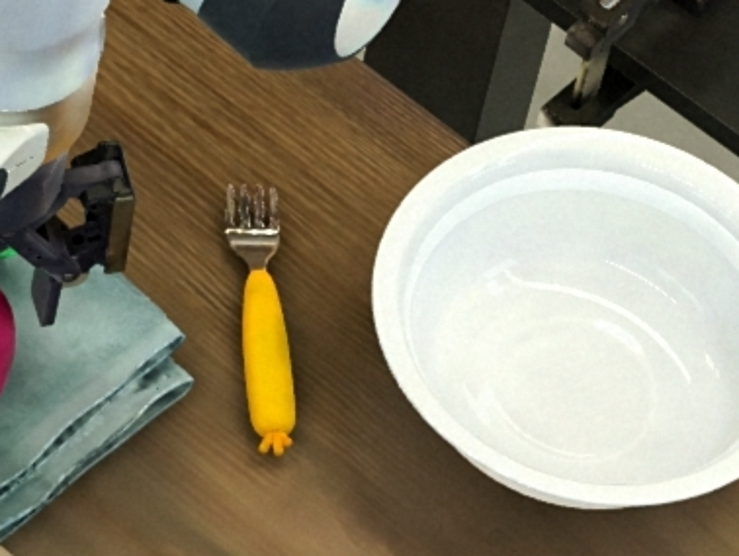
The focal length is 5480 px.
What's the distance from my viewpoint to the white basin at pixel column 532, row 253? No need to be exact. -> Approx. 2.6 m
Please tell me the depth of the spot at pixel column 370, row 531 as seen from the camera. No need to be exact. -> Approx. 2.5 m
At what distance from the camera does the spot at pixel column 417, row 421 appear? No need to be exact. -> Approx. 2.6 m
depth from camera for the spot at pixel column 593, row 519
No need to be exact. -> Approx. 2.5 m
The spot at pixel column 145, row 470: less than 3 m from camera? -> Yes
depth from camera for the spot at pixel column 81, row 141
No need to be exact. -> Approx. 2.6 m
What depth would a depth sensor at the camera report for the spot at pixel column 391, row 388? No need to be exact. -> Approx. 2.6 m
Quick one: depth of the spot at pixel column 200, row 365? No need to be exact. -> Approx. 2.6 m
